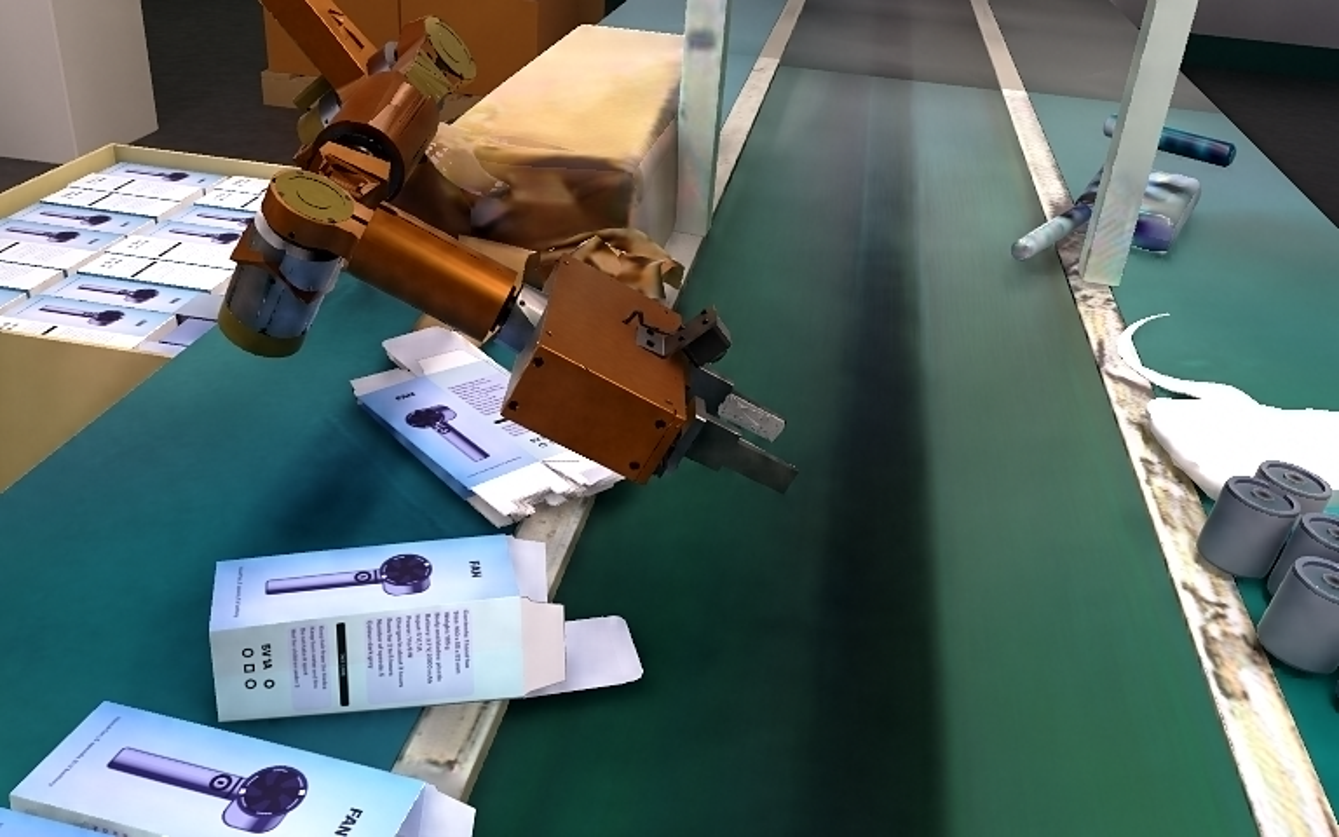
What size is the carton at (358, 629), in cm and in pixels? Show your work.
Real span ≈ 18.2 cm
Endpoints: (211, 643), (564, 611)
Apparent span = √((564 - 211)² + (643 - 611)²) = 354 px
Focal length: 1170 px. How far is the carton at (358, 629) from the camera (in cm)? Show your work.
Depth = focal length · real span / apparent span = 1170 · 18.2 / 354 = 60.2 cm
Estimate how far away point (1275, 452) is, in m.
0.915
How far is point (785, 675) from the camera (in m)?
0.691
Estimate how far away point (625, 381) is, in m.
0.582
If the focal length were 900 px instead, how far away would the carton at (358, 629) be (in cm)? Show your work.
Depth = focal length · real span / apparent span = 900 · 18.2 / 354 = 46.3 cm
